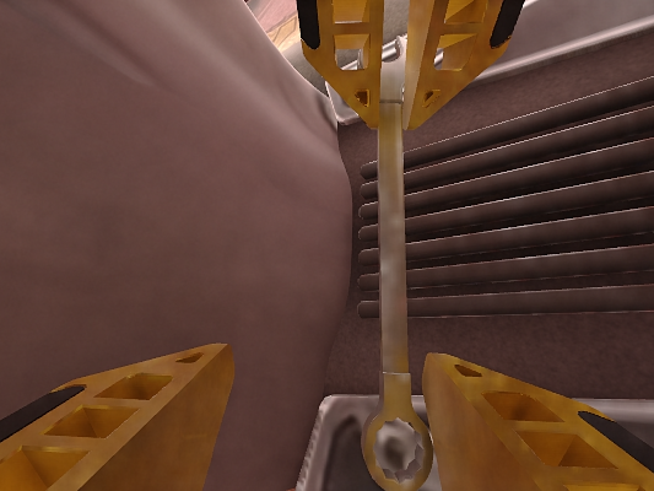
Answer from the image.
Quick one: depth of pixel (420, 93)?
Around 10.5cm
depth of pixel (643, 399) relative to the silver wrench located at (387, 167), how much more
Around 2.4cm
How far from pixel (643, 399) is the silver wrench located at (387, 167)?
Around 16.1cm
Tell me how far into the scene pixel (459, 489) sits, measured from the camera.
Around 6.7cm
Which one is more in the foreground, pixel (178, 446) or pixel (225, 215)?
Pixel (178, 446)
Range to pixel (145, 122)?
Around 15.7cm
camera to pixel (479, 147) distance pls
Around 22.1cm
